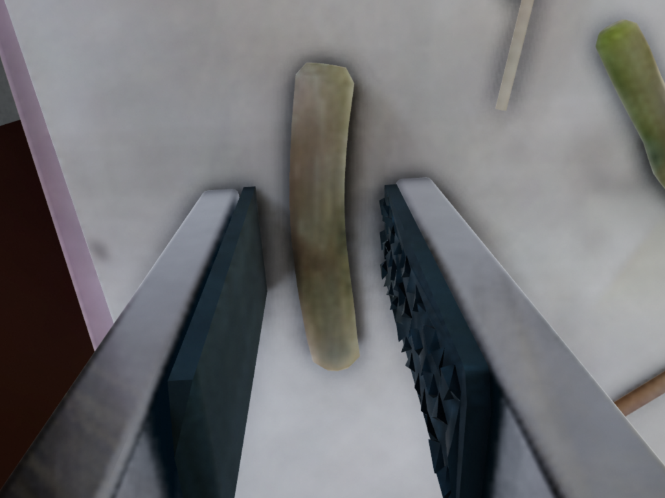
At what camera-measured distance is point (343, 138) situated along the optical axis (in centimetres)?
8.1

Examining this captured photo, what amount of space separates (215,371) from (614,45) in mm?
72

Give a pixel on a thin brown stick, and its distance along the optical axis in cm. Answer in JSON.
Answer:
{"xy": [627, 402], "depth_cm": 10.9}

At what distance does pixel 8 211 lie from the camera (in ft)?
2.79

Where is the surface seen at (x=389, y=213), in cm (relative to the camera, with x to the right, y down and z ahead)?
(0.9, -0.6, 8.4)

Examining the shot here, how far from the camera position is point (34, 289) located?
0.91 metres

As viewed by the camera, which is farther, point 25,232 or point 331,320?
point 25,232

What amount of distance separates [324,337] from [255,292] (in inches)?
0.68

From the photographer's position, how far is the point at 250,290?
7.7 centimetres

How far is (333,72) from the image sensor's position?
76mm

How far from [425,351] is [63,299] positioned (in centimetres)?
98.3

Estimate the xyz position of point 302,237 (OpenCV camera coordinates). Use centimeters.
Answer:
(-0.5, -0.2, 8.5)

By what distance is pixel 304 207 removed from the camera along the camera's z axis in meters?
0.08

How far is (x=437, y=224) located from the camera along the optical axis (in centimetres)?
7.1

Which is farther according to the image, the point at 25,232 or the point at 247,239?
the point at 25,232

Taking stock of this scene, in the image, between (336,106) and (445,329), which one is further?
(336,106)

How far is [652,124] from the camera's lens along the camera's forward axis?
0.08 meters
